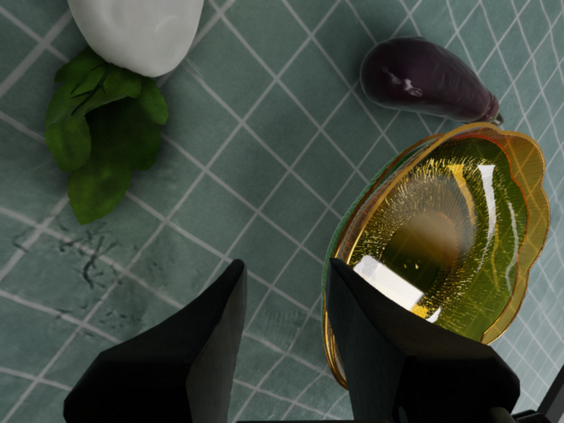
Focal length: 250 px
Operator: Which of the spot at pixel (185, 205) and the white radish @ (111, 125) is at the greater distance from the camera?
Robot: spot at pixel (185, 205)
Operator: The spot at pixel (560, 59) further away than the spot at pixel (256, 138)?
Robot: Yes.
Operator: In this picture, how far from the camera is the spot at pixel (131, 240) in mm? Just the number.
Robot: 152
